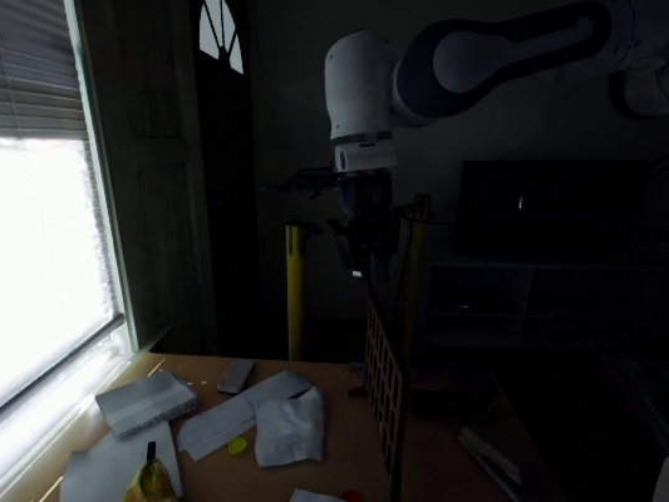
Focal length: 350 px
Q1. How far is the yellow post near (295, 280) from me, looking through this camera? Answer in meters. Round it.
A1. Around 1.1 m.

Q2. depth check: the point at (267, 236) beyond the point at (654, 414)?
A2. Yes.

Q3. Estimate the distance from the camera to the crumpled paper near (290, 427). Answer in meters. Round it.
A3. Around 0.7 m.

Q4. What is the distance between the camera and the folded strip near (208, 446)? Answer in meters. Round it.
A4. Around 0.6 m.

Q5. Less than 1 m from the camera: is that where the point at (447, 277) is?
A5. No.

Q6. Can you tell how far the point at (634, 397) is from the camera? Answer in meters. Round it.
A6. Around 0.8 m.

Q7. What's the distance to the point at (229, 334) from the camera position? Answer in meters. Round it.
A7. Around 1.9 m.

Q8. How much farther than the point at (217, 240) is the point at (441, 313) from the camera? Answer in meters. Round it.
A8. Around 0.4 m.

